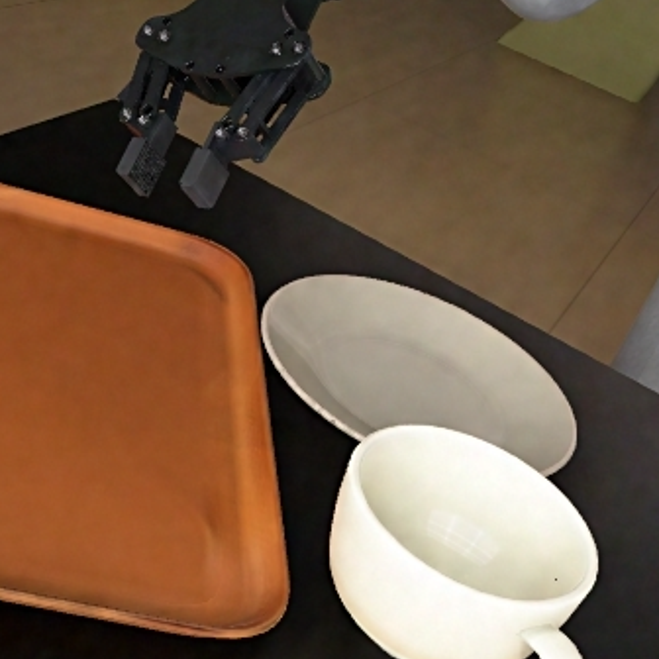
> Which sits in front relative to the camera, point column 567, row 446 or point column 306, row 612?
point column 306, row 612
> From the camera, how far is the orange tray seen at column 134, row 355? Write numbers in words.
six hundred twelve millimetres
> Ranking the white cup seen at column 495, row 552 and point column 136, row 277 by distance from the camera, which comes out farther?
point column 136, row 277
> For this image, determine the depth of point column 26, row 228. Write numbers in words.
six hundred seventy-seven millimetres
